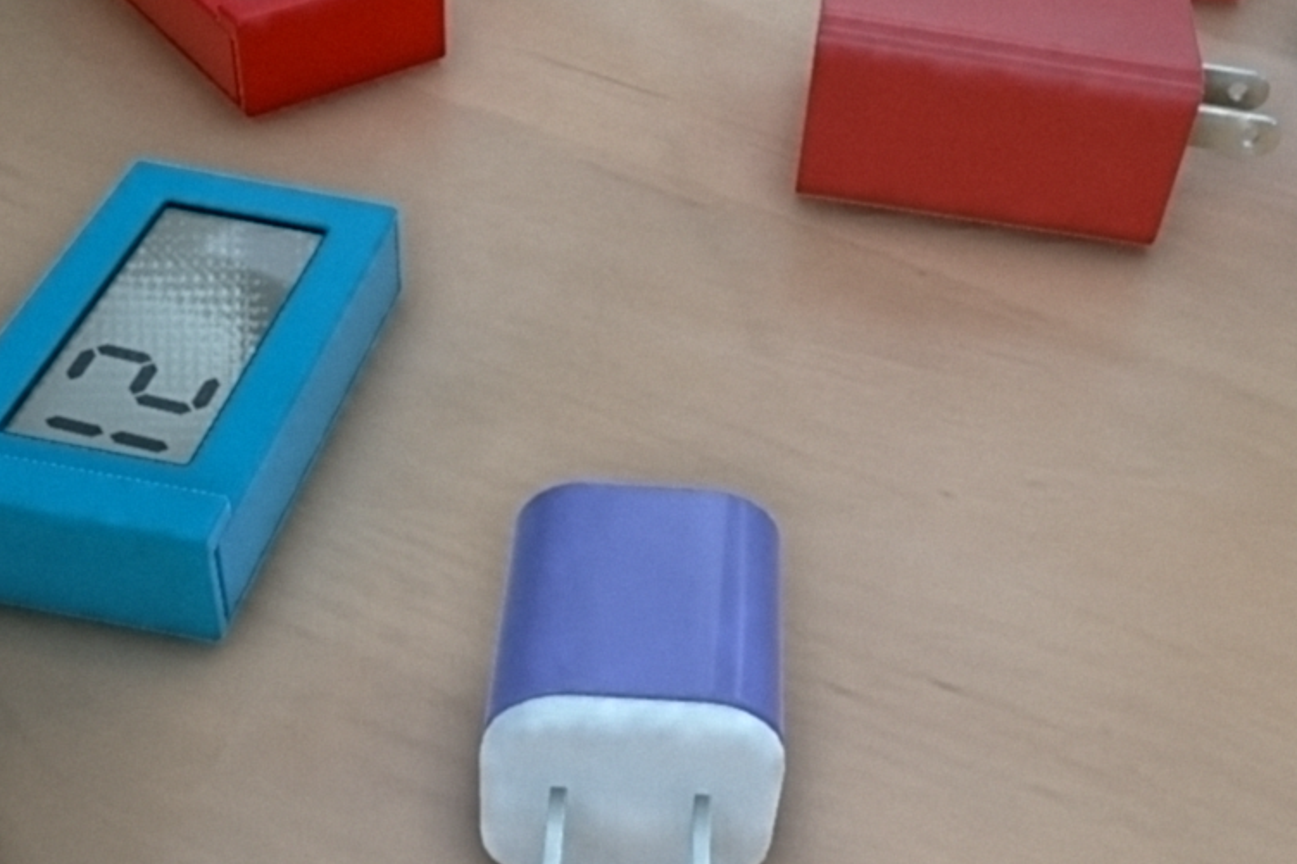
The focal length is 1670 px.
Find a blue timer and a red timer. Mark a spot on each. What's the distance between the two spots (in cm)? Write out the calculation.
Blue timer: at (135, 518), depth ≈ 16.4 cm
Red timer: at (299, 2), depth ≈ 23.8 cm
Offset across the image ≈ 6.7 cm
Depth offset = 23.8 − 16.4 = 7.4 cm
Straight-line distance = √(offset across the image² + depth offset²) = √(6.7² + 7.4²) = 10.0 cm
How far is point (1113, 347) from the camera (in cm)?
23.1
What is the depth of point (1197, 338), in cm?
23.4
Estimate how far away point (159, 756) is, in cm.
16.4
